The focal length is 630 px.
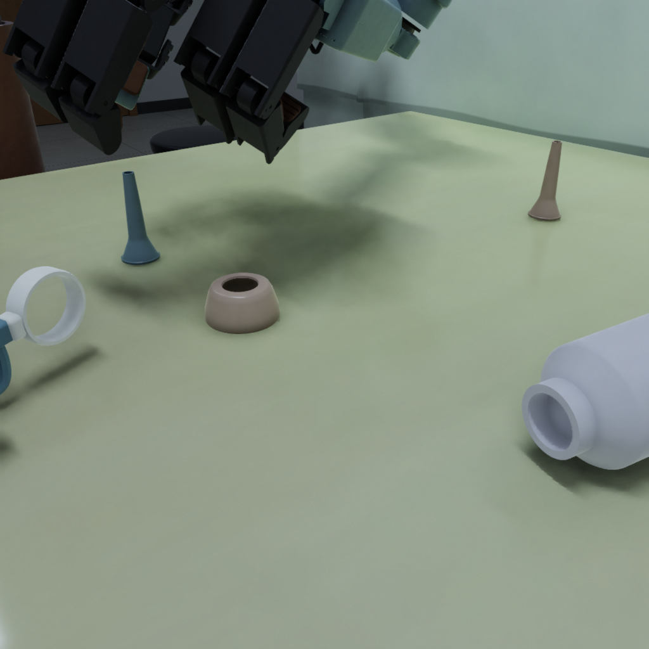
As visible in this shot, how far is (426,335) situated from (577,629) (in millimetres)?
155

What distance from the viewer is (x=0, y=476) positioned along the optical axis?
21.5cm

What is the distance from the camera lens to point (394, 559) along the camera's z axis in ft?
0.61

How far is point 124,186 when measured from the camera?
1.171 feet

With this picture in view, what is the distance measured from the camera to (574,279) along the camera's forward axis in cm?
35.6

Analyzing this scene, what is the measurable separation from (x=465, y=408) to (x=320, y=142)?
462mm

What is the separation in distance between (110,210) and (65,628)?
34.7 cm

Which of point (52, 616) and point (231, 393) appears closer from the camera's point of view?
point (52, 616)

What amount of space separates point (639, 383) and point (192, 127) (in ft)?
6.60

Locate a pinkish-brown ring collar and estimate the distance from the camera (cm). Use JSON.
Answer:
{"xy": [244, 296], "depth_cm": 29.8}

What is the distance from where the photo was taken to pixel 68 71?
26.1 centimetres

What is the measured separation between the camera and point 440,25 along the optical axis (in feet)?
2.42

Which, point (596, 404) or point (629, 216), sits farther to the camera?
point (629, 216)

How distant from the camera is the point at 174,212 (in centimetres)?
45.7

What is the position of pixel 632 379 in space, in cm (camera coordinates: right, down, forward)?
(9.6, 1.7, 19.5)

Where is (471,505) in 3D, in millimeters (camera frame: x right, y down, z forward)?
(48, 59, 204)

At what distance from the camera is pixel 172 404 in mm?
252

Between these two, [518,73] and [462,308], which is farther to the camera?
[518,73]
